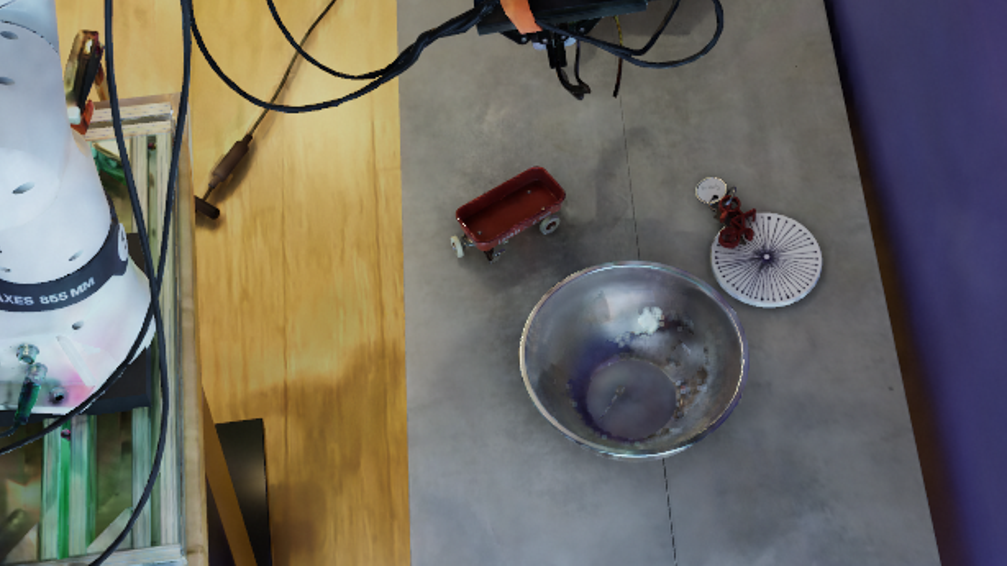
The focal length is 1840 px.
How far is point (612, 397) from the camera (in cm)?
164.0
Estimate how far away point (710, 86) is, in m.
1.852
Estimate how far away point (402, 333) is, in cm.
257.4
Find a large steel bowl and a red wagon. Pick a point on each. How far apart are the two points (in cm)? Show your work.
Large steel bowl: at (647, 307), depth: about 166.1 cm
Red wagon: at (504, 222), depth: about 172.5 cm
Gap in the image plane: about 15.1 cm
Depth gap = 172.5 - 166.1 = 6.4 cm
Distance = sqrt(gap in the image plane^2 + depth gap^2) = sqrt(15.1^2 + 6.4^2) = 16.4 cm
